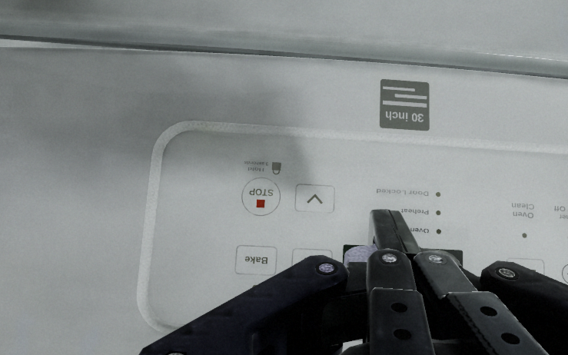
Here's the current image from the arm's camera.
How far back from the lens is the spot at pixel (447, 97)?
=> 21.7 cm.
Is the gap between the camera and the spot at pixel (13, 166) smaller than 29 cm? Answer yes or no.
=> Yes.
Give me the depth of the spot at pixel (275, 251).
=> 20.8 cm.
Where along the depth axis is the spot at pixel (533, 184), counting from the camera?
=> 21.3 cm.
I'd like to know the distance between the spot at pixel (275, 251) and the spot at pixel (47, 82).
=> 13.2 cm.
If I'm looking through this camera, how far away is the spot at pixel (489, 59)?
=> 26.3 cm.
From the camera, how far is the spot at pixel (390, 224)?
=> 15.3 cm.
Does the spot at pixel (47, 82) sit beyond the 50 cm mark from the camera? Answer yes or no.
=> No.
